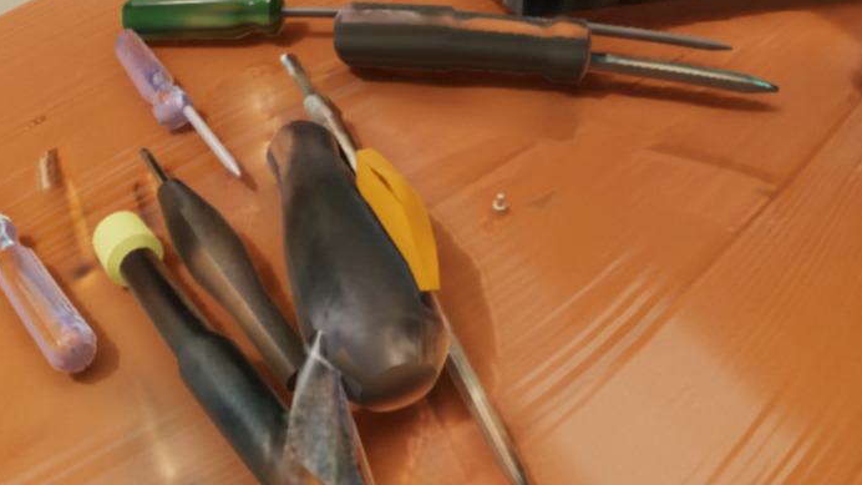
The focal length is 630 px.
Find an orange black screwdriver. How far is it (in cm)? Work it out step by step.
Pixel: (359, 226)
Endpoints: (286, 275), (435, 249)
Size in pixels = sqrt((435 - 286)^2 + (275 - 249)^2) = 151 px
True size ≈ 2.9 cm
Depth = focal length * true size / size in pixels = 630 * 2.9 / 151 = 12.1 cm
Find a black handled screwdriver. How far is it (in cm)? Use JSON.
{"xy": [451, 40], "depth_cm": 17.1}
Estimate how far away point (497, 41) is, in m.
0.17
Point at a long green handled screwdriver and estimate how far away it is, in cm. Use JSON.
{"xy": [232, 14], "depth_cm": 19.8}
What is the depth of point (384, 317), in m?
0.10
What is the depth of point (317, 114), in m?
0.17
